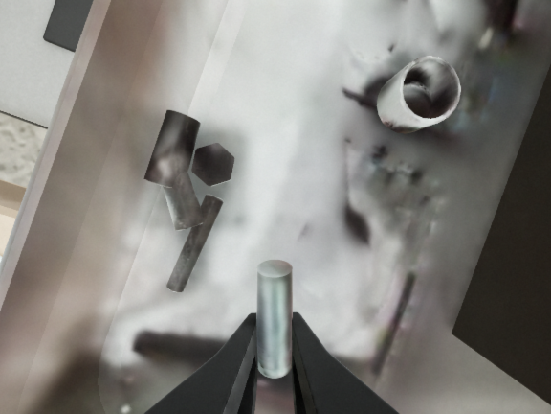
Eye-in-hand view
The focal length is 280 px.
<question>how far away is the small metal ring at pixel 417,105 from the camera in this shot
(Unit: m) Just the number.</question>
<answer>0.128</answer>
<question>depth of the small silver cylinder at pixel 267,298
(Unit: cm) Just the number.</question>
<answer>9.1</answer>
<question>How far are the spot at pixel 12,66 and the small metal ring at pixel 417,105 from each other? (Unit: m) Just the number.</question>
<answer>0.656</answer>
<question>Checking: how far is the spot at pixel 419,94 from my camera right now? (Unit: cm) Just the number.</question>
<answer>12.8</answer>
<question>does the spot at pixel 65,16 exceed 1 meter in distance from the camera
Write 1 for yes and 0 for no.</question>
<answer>0</answer>
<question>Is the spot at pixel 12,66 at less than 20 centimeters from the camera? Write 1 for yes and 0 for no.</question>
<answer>0</answer>
